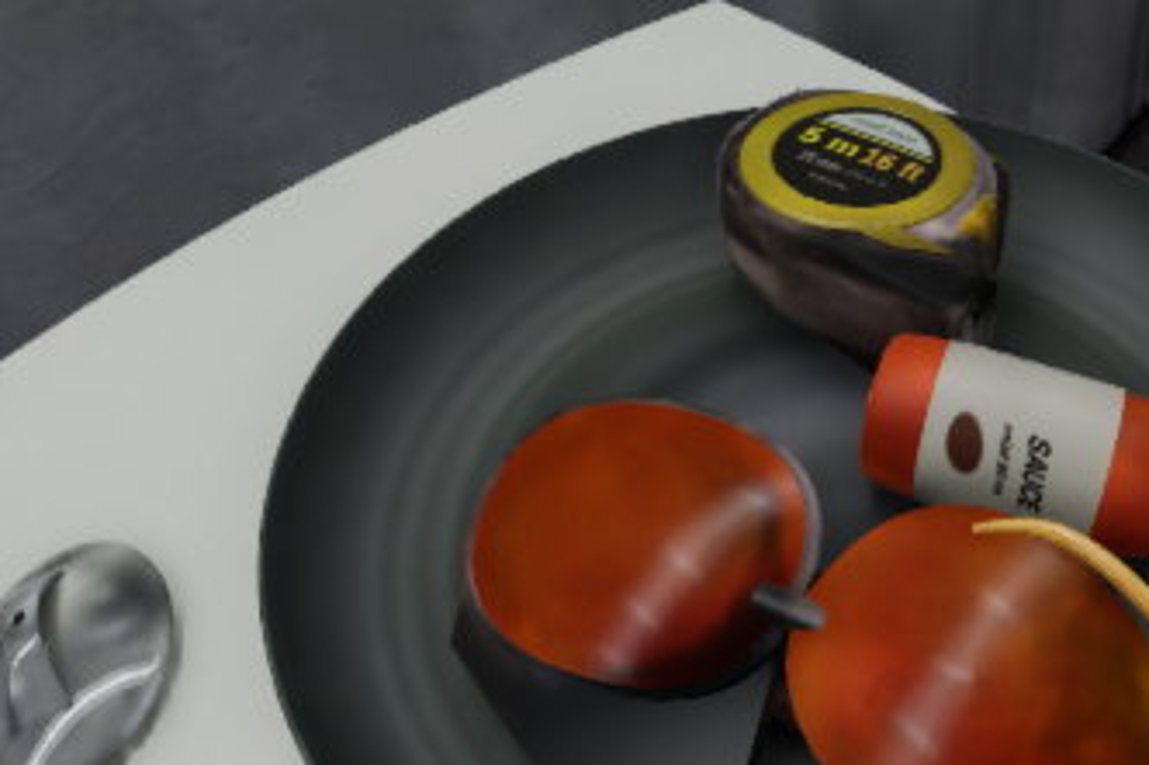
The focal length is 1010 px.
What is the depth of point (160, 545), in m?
0.25
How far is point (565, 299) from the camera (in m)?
0.27
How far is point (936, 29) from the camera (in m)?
1.15
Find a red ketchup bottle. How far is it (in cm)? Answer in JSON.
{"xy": [1001, 424], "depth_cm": 19.3}
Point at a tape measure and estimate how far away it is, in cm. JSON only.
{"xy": [918, 244], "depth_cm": 21.3}
